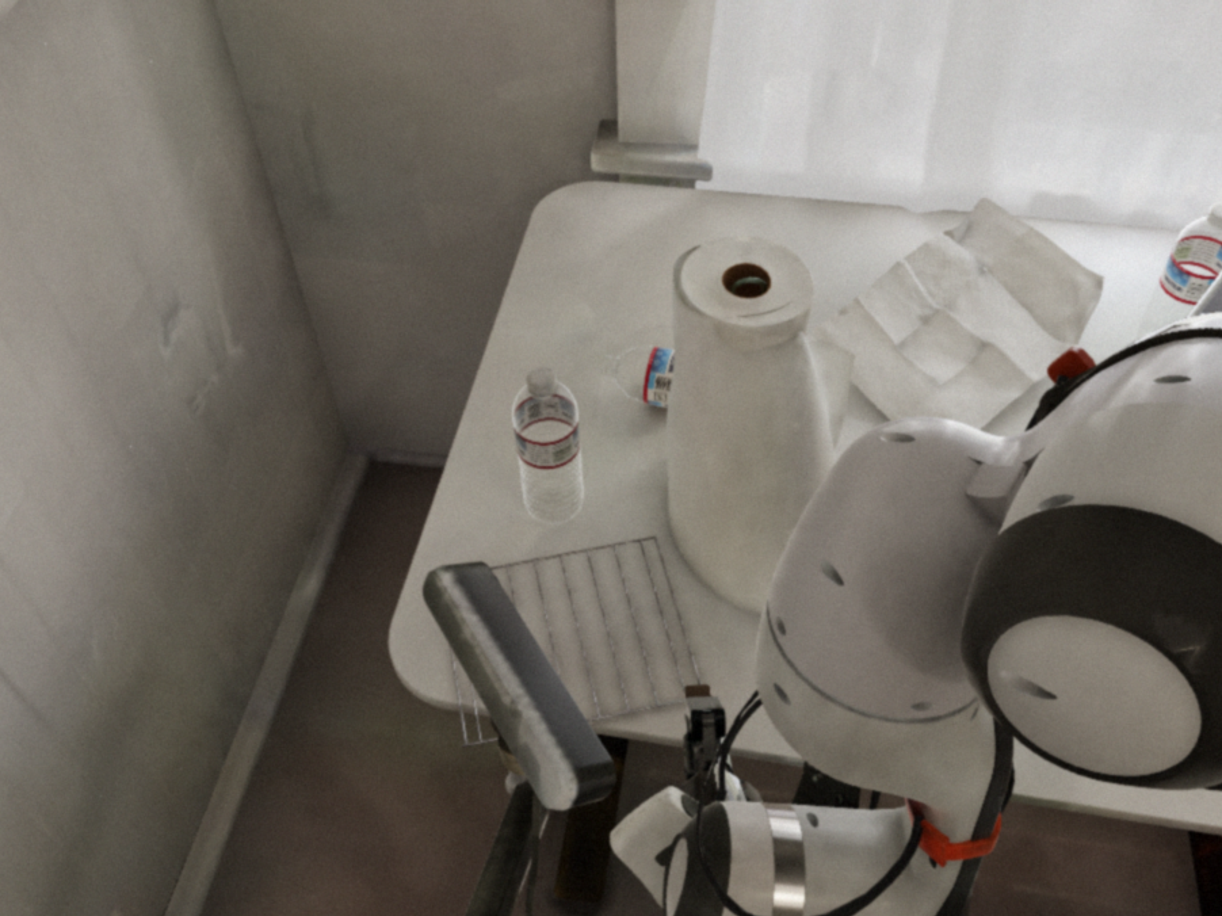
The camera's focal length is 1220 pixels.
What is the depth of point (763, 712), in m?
1.14
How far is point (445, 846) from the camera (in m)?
1.85
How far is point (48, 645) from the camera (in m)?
1.43
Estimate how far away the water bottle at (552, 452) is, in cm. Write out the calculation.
True span ~ 6.2 cm
Edge pixels: (519, 456), (581, 450)
Apparent span = sqrt((581 - 519)**2 + (456 - 450)**2) = 62 px
Depth = focal length * true span / apparent span = 1220 * 6.2 / 62 = 122.0 cm
